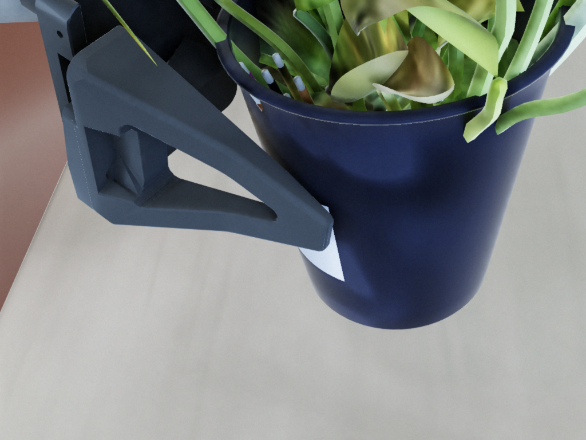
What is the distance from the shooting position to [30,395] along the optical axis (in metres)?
0.365

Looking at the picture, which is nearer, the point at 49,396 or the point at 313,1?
the point at 313,1

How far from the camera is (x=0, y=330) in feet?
1.296

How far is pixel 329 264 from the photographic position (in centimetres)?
24.0

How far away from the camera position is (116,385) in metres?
0.363

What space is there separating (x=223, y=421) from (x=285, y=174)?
16.7 centimetres

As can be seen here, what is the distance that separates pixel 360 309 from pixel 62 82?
11.8cm

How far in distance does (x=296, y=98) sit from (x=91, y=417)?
0.666 ft

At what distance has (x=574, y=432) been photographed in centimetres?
31.8

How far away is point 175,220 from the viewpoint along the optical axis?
24.0 centimetres

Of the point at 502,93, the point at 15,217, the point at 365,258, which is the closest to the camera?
the point at 502,93

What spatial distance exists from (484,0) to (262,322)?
0.237 meters

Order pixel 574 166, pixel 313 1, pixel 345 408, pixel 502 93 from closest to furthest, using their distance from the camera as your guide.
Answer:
pixel 502 93, pixel 313 1, pixel 345 408, pixel 574 166

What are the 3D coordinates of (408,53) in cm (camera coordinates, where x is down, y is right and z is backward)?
(-3.6, 2.5, -17.0)

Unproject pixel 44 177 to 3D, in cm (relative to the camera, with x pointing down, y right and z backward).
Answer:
(-8.6, -51.1, -161.8)

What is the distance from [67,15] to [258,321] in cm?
19.8

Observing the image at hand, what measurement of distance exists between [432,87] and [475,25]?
0.025 metres

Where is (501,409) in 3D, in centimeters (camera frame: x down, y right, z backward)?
(7.9, 8.7, -32.9)

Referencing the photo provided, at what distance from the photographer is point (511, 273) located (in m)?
0.380

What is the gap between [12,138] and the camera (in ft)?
5.677

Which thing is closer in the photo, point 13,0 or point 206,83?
point 206,83

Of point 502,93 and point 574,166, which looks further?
point 574,166

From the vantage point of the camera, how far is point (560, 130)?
0.448 meters
